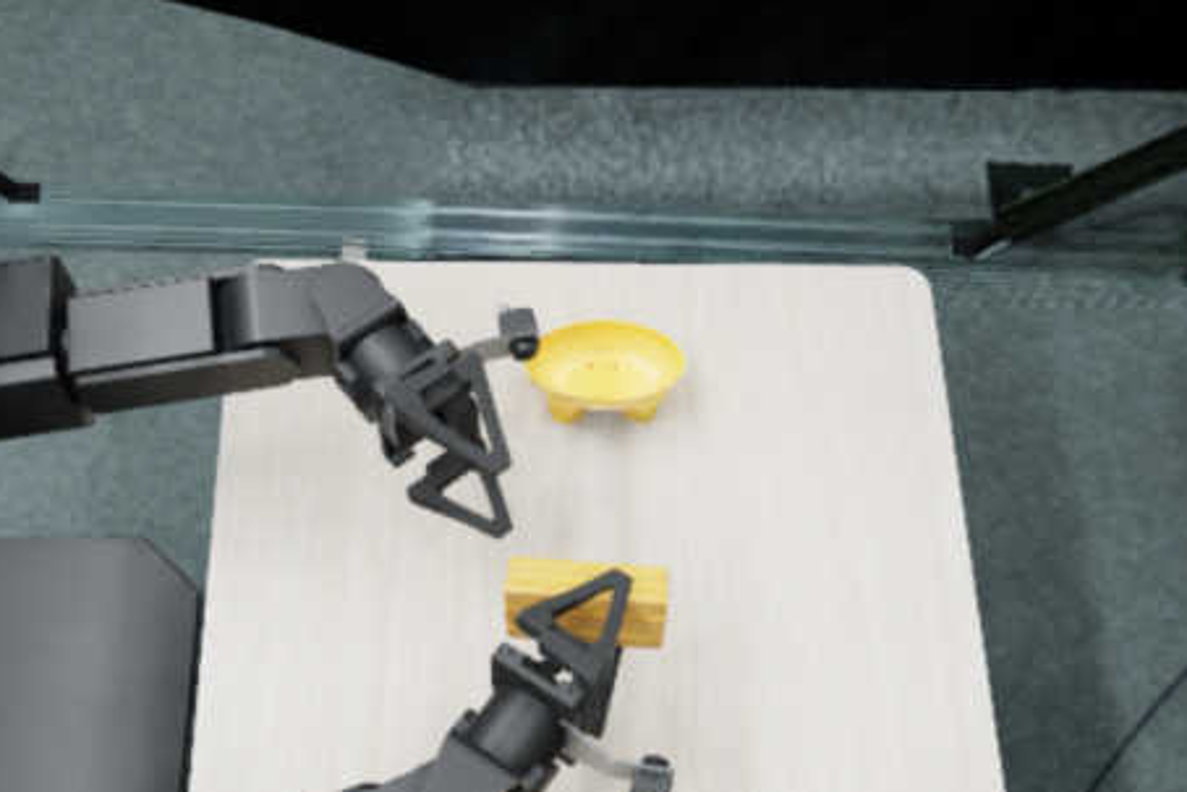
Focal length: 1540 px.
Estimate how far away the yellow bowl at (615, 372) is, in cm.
123.4
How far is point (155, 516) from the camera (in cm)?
187.1
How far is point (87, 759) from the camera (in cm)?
147.6
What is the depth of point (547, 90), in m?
2.213
